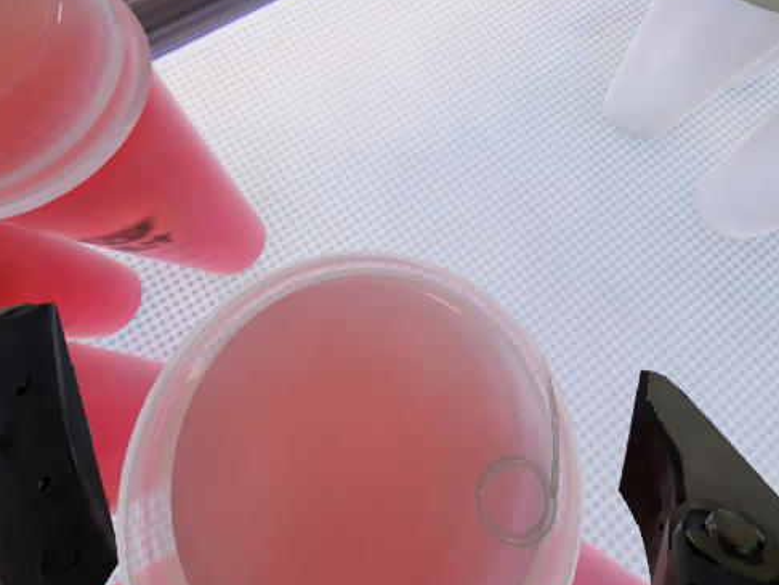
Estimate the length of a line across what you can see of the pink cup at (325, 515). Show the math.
True span: about 8.4 cm
Edges: (117, 515), (583, 515)
Apparent span = 583 - 117 = 466 px
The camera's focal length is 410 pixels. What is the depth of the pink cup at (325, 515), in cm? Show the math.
Distance = focal length * true span / apparent span = 410 * 8.4 / 466 = 7.4 cm
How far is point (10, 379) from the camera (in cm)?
6.2
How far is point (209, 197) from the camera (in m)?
0.19
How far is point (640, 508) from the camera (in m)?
0.07
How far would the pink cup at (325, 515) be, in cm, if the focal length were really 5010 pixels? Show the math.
Distance = focal length * true span / apparent span = 5010 * 8.4 / 466 = 90.3 cm
